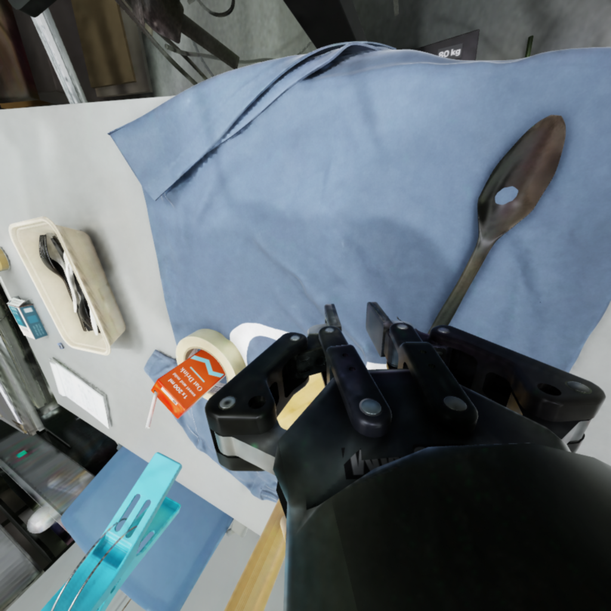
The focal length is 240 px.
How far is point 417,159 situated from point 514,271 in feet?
0.361

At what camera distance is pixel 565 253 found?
16.7cm

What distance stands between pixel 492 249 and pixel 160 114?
320 mm

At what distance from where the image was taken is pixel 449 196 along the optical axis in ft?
0.592

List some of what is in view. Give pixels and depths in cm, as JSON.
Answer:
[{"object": "white notepad", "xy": [67, 377], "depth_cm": 64.3}, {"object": "light blue clothespin", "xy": [101, 577], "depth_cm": 14.5}, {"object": "beige food tray", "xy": [104, 308], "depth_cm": 39.7}, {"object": "dark plastic spoon", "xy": [520, 163], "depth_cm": 15.6}, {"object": "red drink carton", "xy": [170, 390], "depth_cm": 28.9}]

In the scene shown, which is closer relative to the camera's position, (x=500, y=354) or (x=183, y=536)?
(x=500, y=354)

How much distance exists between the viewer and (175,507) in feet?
0.717

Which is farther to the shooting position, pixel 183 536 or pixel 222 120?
pixel 183 536

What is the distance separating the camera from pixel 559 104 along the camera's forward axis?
0.142m

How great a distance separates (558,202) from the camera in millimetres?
158

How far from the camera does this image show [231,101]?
8.39 inches

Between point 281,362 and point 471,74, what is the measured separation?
209mm

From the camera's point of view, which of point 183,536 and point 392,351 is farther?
point 183,536

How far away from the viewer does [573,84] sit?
0.450 ft

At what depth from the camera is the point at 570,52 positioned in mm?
135

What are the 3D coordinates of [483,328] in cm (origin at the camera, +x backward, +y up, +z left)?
(-20.3, -1.9, -14.8)

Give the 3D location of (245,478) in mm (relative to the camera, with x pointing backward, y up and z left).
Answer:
(-454, -323, 112)

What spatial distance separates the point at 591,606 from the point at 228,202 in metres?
0.295
